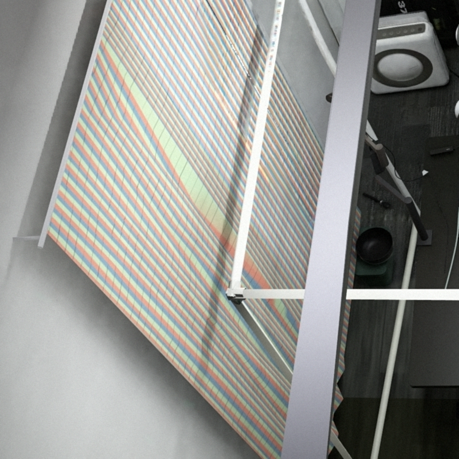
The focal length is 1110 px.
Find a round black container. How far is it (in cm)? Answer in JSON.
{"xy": [371, 247], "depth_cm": 532.7}
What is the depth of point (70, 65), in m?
3.172
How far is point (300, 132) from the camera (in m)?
4.723
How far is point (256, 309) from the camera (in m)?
4.152
